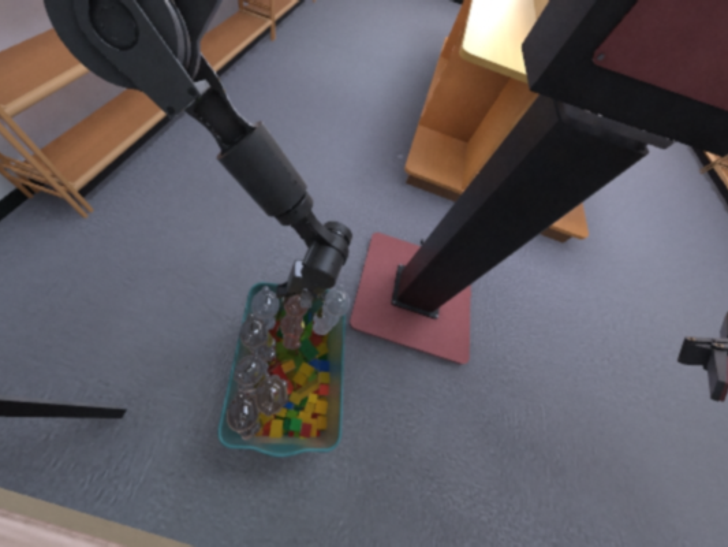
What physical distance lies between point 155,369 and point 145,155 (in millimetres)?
985

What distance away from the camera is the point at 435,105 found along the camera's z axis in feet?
4.946

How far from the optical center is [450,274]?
862mm

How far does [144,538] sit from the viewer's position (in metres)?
0.157

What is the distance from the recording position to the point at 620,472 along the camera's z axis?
1053 mm

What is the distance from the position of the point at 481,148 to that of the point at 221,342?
1412mm

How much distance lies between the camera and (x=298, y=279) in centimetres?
57.7

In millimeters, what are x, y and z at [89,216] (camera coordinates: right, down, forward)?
(-1078, -223, 943)

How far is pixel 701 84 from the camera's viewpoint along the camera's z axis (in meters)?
0.399

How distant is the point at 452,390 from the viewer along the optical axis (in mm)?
1023

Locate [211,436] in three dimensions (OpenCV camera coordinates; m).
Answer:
(-0.457, 0.477, 0.750)

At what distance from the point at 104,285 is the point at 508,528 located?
4.978 feet

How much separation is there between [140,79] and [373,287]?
0.968 meters

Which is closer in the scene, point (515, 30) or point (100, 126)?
point (100, 126)

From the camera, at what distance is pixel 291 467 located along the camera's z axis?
77.6cm

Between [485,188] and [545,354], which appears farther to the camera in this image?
[545,354]

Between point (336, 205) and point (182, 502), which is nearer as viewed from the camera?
point (182, 502)

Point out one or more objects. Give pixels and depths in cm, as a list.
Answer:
- bear coin bank (242,419): 57.7 cm
